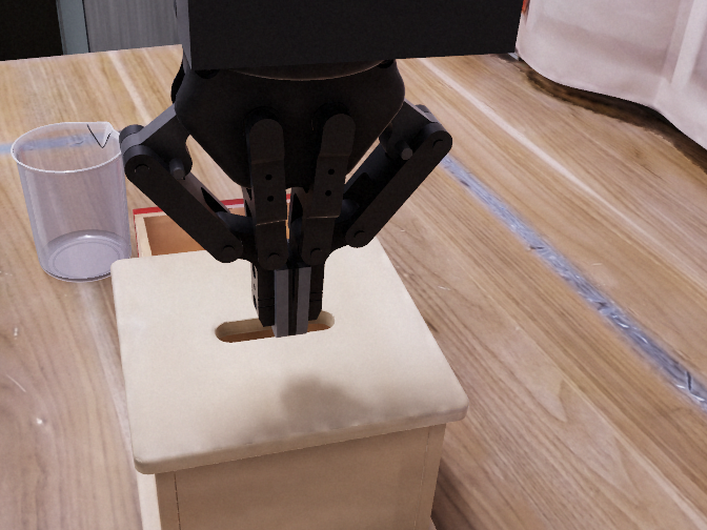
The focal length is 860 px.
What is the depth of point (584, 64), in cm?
90.0
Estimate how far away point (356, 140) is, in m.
0.320
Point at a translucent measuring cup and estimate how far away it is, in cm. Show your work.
Pixel: (58, 161)
Edges: (62, 123), (83, 281)
Size in the image = sqrt((83 - 62)^2 + (281 - 123)^2) = 159 px
Physical size ≈ 11.6 cm
Depth = focal length * physical size / size in the image = 860 * 11.6 / 159 = 62.7 cm
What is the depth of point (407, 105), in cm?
32.5
